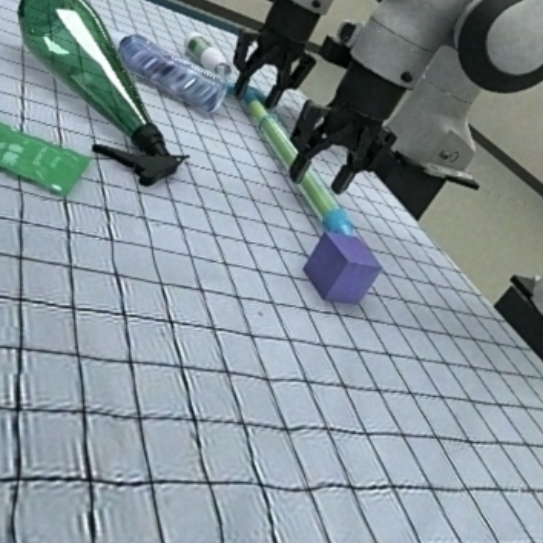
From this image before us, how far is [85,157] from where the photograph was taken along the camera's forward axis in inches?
24.36

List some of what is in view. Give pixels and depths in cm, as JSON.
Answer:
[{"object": "plastic water bottle", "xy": [181, 77], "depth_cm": 86.3}, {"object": "purple block", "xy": [341, 272], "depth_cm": 60.4}, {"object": "green packet", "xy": [11, 154], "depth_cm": 55.1}, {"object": "green spray bottle", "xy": [48, 5], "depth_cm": 70.1}]

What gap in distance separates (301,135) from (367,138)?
88 mm

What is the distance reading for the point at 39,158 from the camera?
22.20 inches

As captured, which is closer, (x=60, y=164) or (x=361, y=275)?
(x=60, y=164)

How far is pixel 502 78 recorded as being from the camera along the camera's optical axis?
0.603 m

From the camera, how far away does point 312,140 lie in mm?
773

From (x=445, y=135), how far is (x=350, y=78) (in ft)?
1.652

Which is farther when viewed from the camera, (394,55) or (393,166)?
(393,166)

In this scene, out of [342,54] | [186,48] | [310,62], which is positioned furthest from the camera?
[186,48]

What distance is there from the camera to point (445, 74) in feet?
3.698

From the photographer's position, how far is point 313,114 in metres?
0.724

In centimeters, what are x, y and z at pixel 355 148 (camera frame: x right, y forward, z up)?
(10.7, 78.1, 15.9)

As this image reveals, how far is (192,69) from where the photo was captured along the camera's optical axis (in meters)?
0.865

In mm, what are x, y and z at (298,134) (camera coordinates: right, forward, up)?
(33, 759, 173)

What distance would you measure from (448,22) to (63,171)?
1.463ft

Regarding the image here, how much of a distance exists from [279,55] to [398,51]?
12.39 inches

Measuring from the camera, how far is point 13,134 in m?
0.581
